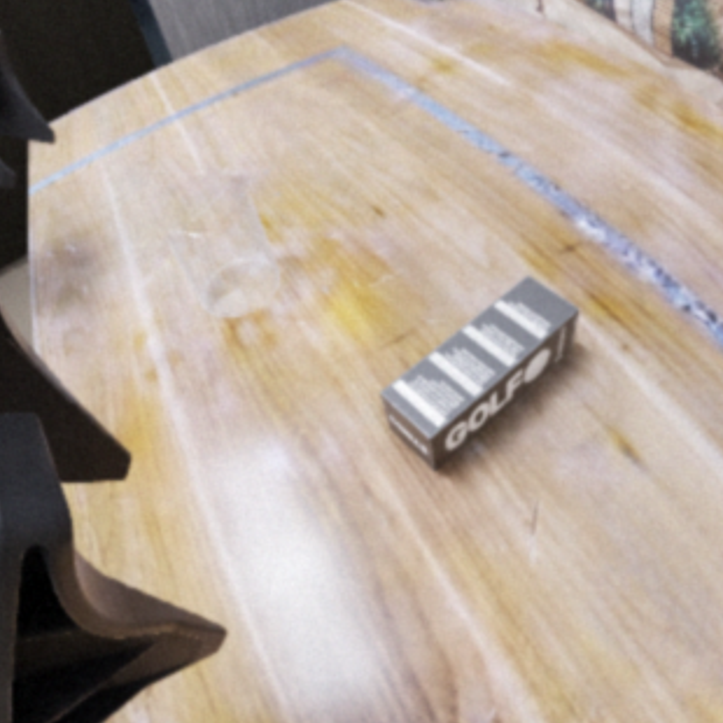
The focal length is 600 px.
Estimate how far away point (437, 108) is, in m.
0.595
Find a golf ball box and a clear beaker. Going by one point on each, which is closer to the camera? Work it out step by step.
Golf ball box: pixel (423, 406), depth ≈ 33.0 cm
Clear beaker: pixel (229, 236), depth ≈ 40.1 cm
Depths: 33.0 < 40.1
Answer: golf ball box
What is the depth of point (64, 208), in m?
0.634
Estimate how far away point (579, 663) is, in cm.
26.5
